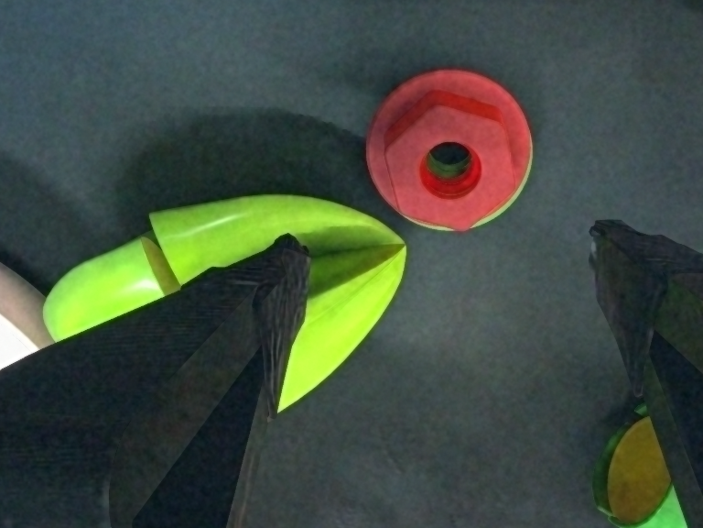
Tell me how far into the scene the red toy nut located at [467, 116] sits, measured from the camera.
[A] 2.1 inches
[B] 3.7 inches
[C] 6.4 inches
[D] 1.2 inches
C

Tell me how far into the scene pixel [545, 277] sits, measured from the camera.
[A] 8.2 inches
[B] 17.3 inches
A

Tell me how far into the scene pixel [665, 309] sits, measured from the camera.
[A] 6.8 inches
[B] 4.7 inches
B

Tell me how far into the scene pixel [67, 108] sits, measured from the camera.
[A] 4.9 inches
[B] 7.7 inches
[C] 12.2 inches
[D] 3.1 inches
B

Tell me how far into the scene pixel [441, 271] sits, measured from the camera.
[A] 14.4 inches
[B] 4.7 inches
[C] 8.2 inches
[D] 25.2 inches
C

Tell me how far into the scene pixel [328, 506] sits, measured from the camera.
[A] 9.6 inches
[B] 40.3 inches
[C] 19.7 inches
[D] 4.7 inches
A

